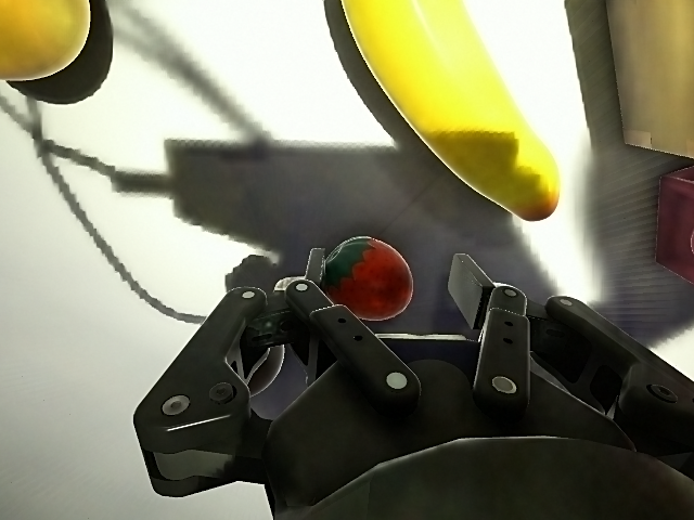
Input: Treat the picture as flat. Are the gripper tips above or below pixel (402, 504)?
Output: The gripper tips appear above pixel (402, 504) in the picture.
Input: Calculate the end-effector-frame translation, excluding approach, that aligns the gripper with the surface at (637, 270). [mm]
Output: About 148 millimeters to the right and 11 millimeters down.
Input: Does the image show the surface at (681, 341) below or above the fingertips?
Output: In the image, the surface at (681, 341) is below the fingertips.
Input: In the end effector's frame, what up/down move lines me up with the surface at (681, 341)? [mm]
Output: The gripper's vertical error to the surface at (681, 341), expressed in its own frame, is 65 millimeters down.
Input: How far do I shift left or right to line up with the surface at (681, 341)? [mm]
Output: Best guess: 200 millimeters to the right.
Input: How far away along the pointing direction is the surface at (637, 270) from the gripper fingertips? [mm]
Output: Still 6 millimeters.
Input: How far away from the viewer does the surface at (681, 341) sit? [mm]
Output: Somewhere near 215 millimeters.
